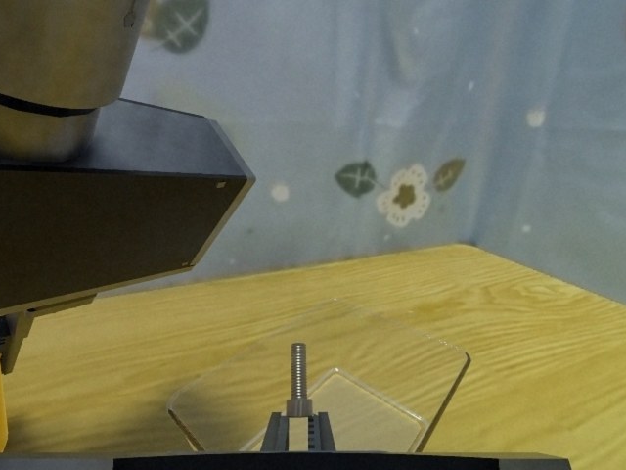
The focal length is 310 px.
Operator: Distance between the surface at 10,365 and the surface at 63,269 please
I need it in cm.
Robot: 12
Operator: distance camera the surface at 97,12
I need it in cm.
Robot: 6
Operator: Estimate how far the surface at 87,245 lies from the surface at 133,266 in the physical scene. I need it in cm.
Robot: 3
